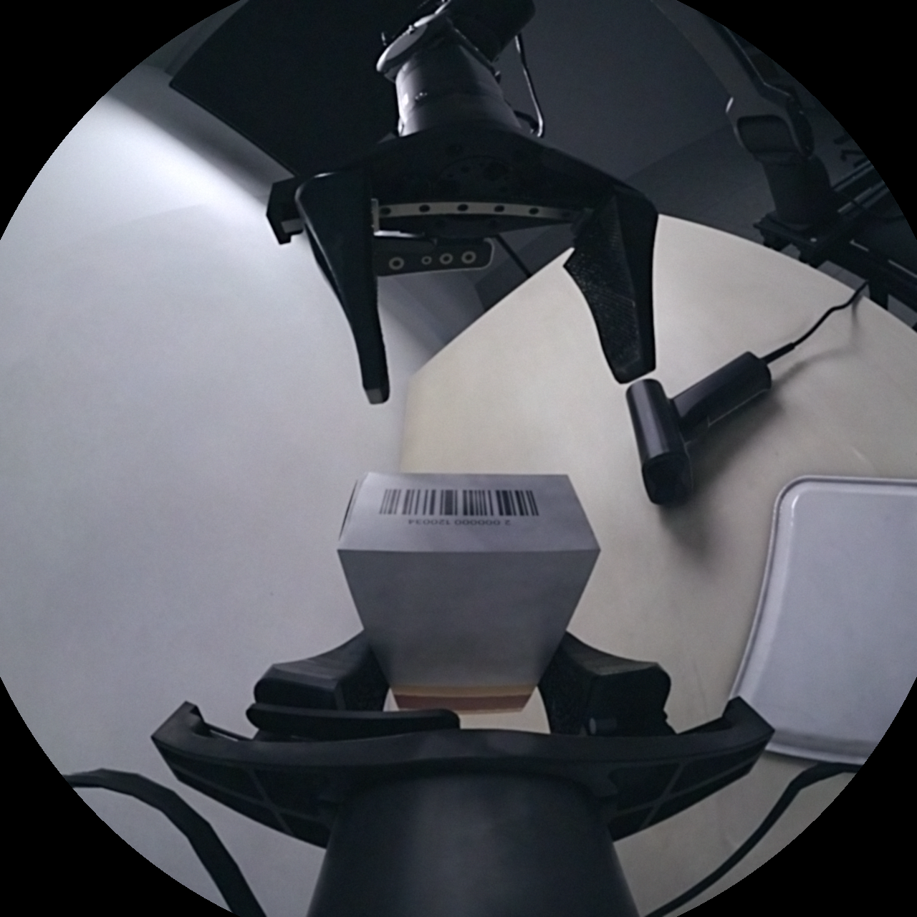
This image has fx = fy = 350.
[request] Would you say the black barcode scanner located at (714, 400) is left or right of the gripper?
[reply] right
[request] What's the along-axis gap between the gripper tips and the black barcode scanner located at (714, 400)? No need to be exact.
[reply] 4 in
